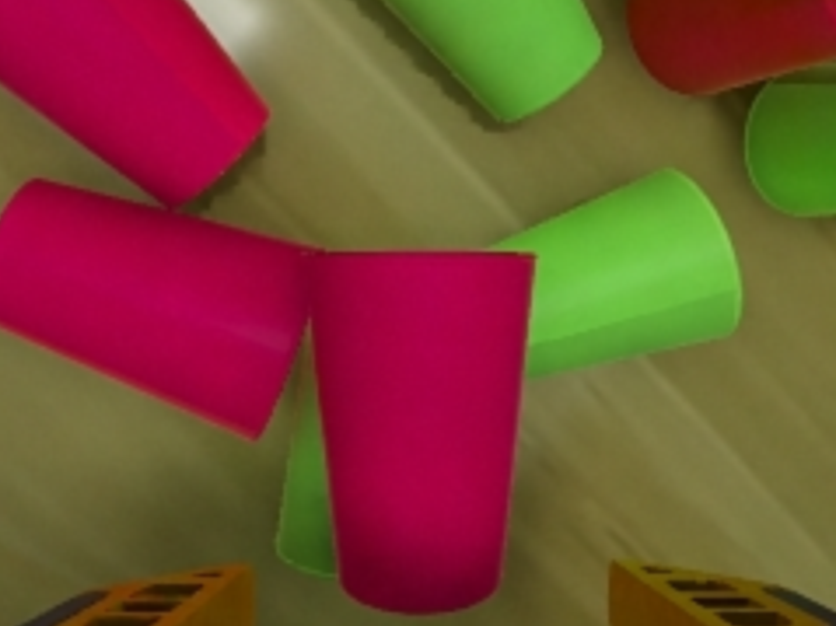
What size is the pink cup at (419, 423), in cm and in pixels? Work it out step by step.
Real span: about 8.4 cm
Edges: (419, 251), (419, 614)
Span in pixels = 614 - 251 = 363 px
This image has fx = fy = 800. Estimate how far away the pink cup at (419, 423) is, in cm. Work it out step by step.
Distance = focal length * real span / span in pixels = 800 * 8.4 / 363 = 18.5 cm
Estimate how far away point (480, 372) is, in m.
0.18
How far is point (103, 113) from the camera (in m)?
0.21
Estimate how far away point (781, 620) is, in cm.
13.1
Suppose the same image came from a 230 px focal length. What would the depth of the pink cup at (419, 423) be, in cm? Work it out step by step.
Distance = focal length * real span / span in pixels = 230 * 8.4 / 363 = 5.3 cm
